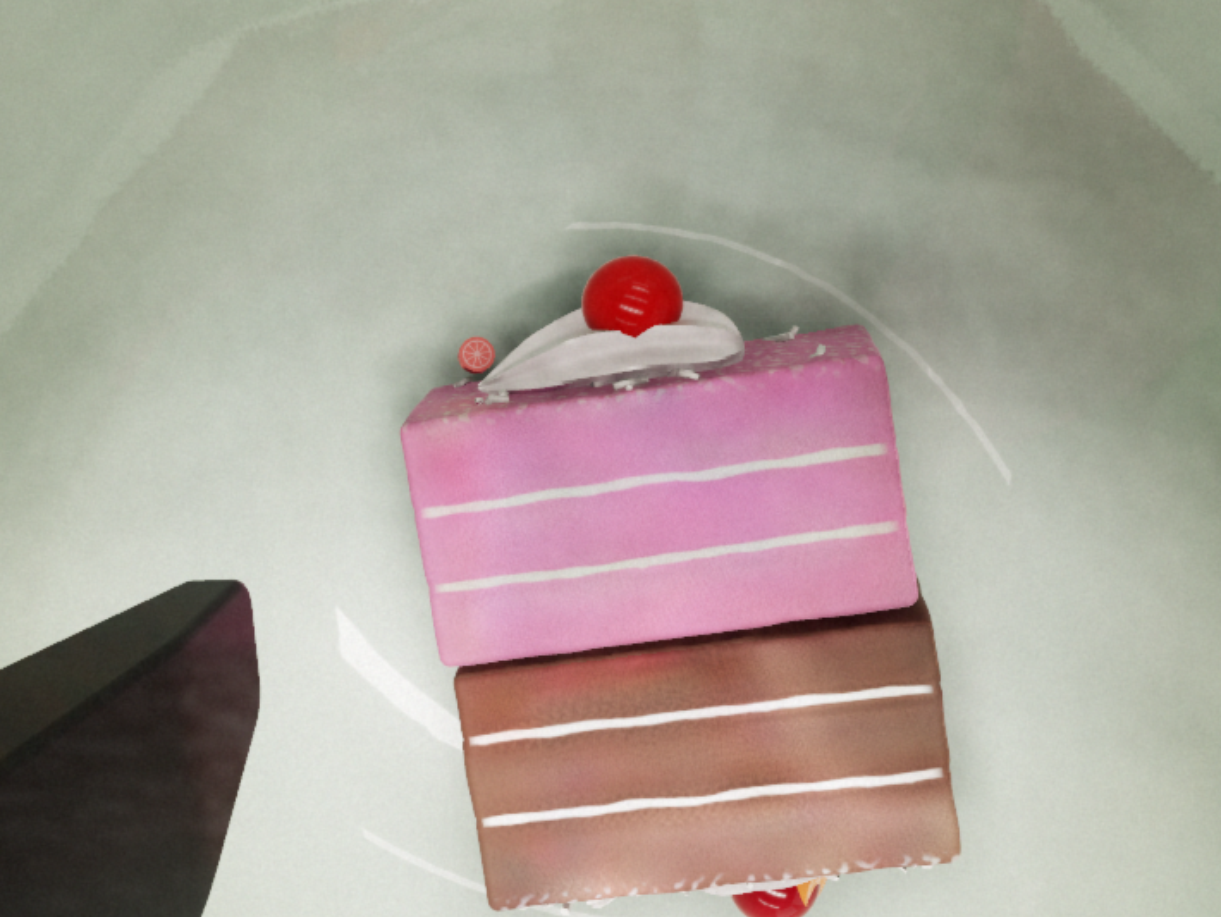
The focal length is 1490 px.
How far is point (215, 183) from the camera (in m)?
0.185
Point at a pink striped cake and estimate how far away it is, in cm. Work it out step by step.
Location: (633, 449)
Edge pixels: (407, 479), (892, 414)
Size in pixels = sqrt((892 - 407)^2 + (479 - 414)^2) = 489 px
True size ≈ 6.2 cm
Distance = focal length * true size / size in pixels = 1490 * 6.2 / 489 = 18.9 cm
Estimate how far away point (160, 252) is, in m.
0.187
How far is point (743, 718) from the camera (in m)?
0.191
